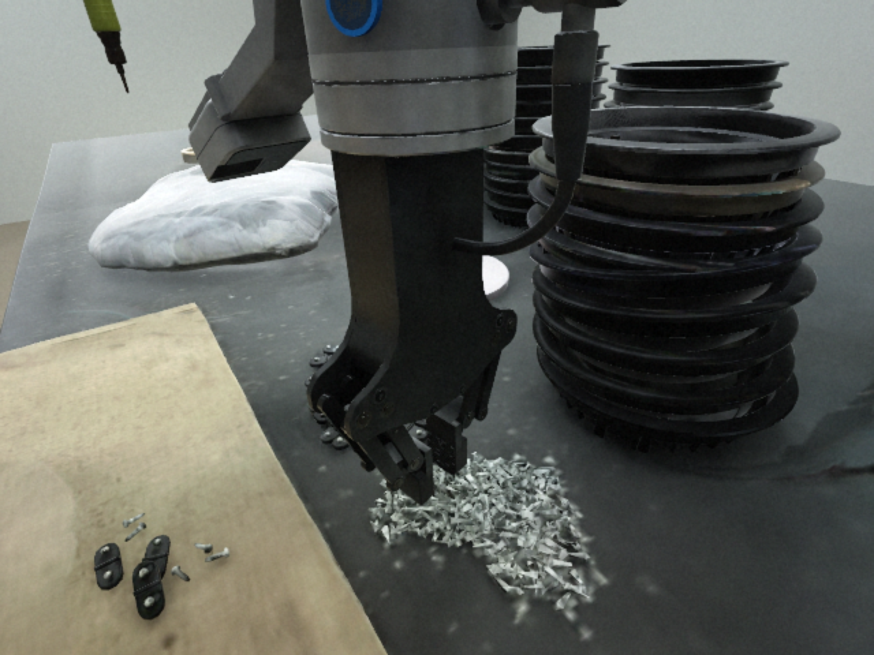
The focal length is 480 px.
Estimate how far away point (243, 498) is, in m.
0.234
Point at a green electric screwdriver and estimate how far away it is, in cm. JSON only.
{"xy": [105, 8], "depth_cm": 68.2}
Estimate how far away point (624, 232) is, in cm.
21.5
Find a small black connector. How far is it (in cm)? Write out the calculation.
Location: (148, 588)
Opposite edges: (142, 562), (153, 617)
Apparent size = √((153 − 142)² + (617 − 562)²) = 56 px
Real size ≈ 2.3 cm
Distance = focal length × real size / apparent size = 480 × 2.3 / 56 = 19.7 cm
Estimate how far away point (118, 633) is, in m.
0.184
